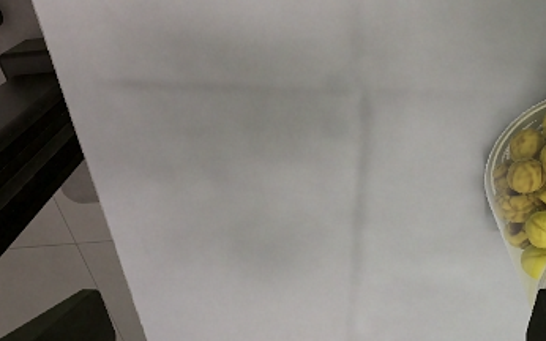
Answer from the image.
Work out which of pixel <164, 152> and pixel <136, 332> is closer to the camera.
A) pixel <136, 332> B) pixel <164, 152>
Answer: B
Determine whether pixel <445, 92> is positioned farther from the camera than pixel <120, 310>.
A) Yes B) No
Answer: B
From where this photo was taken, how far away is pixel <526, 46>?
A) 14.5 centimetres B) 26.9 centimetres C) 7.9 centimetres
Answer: B
